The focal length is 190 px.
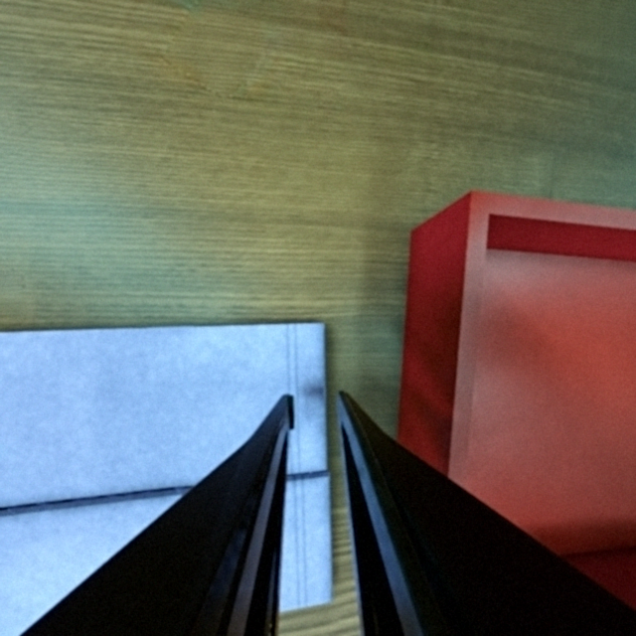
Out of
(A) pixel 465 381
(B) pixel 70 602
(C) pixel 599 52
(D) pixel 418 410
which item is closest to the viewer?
(B) pixel 70 602

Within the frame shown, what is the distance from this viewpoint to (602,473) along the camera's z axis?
0.429ft

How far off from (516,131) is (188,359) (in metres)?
0.23

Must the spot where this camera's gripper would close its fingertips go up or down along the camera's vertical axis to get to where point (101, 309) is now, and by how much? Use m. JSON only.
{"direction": "up", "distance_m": 0.044}

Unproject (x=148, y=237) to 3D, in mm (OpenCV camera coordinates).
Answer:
(-85, -41, 97)

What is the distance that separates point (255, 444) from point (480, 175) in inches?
6.90

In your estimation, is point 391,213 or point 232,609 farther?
point 391,213

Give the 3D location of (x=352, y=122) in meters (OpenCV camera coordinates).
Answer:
(0.019, -0.106, 0.104)

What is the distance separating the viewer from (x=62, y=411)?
3.47 inches

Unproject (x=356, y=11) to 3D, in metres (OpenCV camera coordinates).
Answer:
(0.020, -0.162, 0.101)

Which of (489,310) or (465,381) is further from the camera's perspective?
(489,310)

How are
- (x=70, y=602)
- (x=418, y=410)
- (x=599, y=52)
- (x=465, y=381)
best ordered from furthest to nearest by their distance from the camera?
(x=599, y=52), (x=418, y=410), (x=465, y=381), (x=70, y=602)

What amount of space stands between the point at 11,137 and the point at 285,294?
0.468 feet

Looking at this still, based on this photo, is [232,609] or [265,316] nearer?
[232,609]

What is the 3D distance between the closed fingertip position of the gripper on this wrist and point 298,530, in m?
0.08

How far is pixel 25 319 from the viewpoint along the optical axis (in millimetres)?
93

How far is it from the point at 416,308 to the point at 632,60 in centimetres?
21.6

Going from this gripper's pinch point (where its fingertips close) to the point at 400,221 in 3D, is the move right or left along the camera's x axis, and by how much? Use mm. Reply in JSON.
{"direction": "right", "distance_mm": 49}

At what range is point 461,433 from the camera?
0.08 m

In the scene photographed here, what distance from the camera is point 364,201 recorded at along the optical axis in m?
0.11

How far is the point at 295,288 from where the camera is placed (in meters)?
0.11

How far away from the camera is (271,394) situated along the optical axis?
98mm

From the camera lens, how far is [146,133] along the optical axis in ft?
0.31

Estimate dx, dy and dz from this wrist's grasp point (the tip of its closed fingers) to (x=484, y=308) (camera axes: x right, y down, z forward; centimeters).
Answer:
(10.0, -4.5, 2.4)

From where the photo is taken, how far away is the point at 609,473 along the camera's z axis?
0.13 metres

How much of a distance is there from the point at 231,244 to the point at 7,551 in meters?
0.18

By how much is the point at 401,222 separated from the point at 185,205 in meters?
0.12
